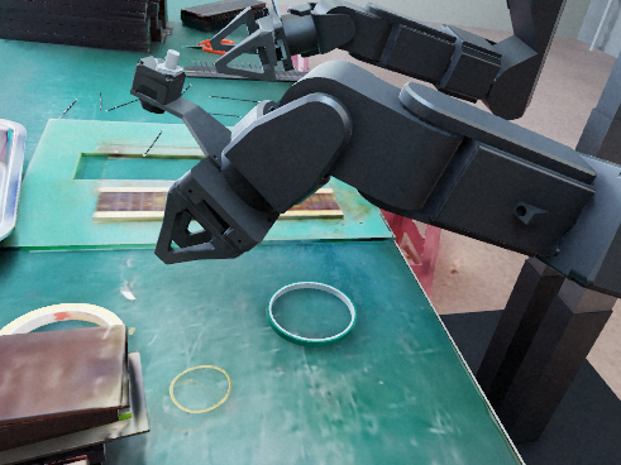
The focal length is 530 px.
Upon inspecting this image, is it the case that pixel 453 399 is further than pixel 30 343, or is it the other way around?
pixel 453 399

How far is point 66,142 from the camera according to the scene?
2.320ft

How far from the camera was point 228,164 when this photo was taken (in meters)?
0.367

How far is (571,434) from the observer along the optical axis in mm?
1030

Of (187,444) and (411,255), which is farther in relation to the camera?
(411,255)

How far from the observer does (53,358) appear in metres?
0.316

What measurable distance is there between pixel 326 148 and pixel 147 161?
1.436ft

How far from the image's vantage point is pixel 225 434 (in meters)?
0.382

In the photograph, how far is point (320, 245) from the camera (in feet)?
1.930

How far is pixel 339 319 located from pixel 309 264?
0.278ft

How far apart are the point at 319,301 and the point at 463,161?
0.228 m

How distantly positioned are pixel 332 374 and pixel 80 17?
2.903 feet

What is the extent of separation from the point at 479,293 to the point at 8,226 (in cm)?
157.8

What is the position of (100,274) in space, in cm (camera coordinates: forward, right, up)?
(51.0, -19.3, -4.0)

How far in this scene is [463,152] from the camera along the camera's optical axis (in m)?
0.337

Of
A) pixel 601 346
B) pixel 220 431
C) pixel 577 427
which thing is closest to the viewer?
pixel 220 431

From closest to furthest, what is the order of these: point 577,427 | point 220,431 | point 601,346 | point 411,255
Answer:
point 220,431, point 577,427, point 601,346, point 411,255

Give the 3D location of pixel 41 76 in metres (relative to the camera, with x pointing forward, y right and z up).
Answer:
(0.894, -0.428, 0.250)

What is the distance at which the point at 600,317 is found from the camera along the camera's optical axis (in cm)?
81.6

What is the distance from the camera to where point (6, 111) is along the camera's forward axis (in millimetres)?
772

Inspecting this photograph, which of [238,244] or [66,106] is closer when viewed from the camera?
[238,244]

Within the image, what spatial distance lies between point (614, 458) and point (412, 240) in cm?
94.5

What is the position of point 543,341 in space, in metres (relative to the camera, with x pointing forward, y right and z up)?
(0.867, 0.398, -0.187)
